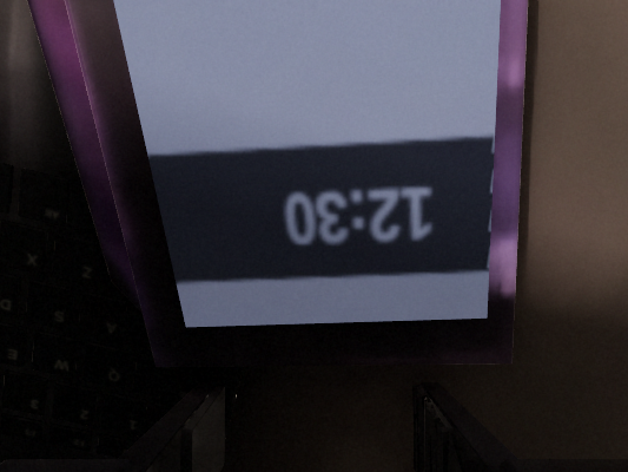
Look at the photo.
camera range gap point (442, 340) over point (434, 104) (centimeters) = 2.2
Euclidean point (606, 268)–point (627, 312) (centimeters) = 2.1
point (309, 120) distance to camera (centimeters) = 13.2
point (309, 120) ↔ point (434, 104) distance (centimeters) = 3.3
point (463, 441) vs point (606, 268) nearer = point (463, 441)
point (627, 312) camera range (centimeters) = 18.6
